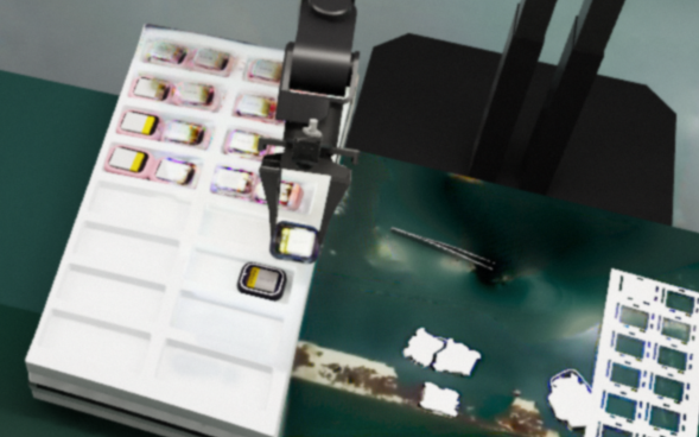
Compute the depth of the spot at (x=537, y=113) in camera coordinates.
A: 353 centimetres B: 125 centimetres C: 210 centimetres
C

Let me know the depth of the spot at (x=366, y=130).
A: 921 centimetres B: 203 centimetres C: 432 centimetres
B

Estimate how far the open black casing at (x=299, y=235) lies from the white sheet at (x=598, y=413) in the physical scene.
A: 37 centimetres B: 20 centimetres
A

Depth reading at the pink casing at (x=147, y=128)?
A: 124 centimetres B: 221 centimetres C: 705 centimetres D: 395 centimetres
A

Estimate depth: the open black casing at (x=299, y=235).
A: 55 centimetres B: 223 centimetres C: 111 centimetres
C

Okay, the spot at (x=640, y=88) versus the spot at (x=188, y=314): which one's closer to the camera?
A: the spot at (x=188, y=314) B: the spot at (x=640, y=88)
A

